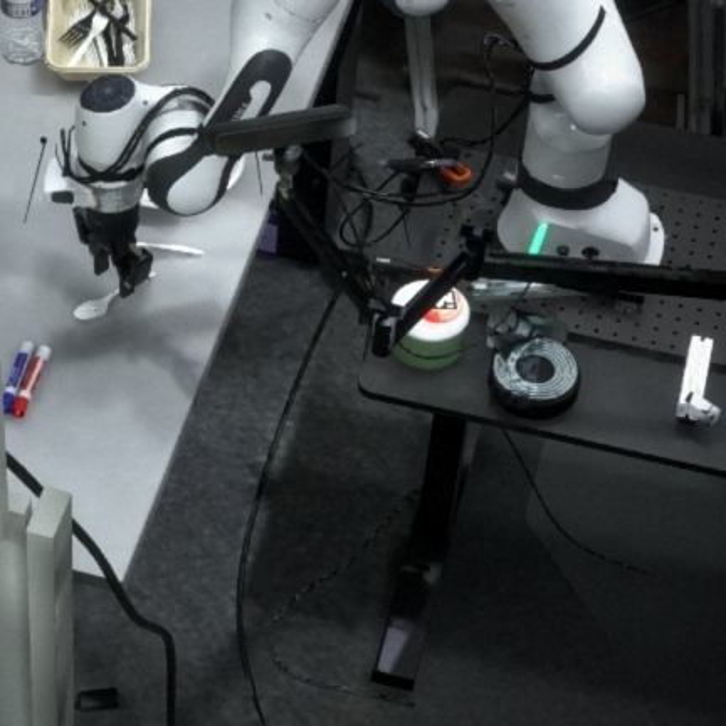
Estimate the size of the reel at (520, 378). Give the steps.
Actual size ~ 12.1 cm
Edge pixels: (487, 376), (581, 382)
Size in the image = sqrt((581 - 487)**2 + (382 - 376)**2) = 94 px
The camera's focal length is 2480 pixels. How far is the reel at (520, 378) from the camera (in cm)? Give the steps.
Depth = focal length * actual size / size in the image = 2480 * 12.1 / 94 = 319.2 cm
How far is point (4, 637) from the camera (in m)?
2.216
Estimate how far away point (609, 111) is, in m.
3.052
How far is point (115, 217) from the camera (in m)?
3.223
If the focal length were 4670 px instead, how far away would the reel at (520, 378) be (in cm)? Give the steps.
Depth = focal length * actual size / size in the image = 4670 * 12.1 / 94 = 601.1 cm
